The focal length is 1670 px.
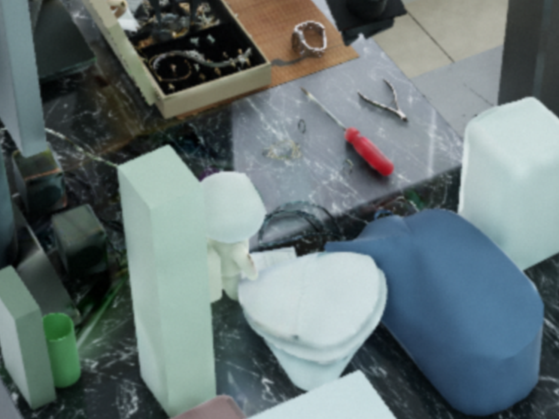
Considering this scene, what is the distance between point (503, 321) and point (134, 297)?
45.3 centimetres

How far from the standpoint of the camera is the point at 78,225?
7.380ft

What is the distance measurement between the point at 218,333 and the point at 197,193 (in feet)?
1.29

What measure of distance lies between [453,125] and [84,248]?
1.17m

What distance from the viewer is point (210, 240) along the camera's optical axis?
217.1 cm

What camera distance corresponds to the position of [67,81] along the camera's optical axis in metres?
2.56

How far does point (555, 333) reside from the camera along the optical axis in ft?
7.22

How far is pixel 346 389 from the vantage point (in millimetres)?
1549

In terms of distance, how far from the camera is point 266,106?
2.52 m

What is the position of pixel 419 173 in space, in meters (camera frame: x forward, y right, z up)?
(2.413, 0.203, 0.052)

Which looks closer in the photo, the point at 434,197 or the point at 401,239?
the point at 401,239

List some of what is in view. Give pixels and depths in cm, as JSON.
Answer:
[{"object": "white storage container", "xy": [497, 193], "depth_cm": 215.7}, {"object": "tall pale green box", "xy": [163, 246], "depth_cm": 189.0}, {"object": "blue bag", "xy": [482, 328], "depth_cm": 205.3}]

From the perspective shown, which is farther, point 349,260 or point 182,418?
point 349,260

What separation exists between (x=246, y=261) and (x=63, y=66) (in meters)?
0.55

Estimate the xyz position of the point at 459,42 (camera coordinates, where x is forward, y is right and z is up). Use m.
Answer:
(3.769, 0.408, 0.378)

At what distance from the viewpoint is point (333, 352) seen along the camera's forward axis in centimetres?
211.7

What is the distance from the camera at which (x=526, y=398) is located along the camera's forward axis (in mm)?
2126

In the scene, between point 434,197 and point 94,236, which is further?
point 434,197
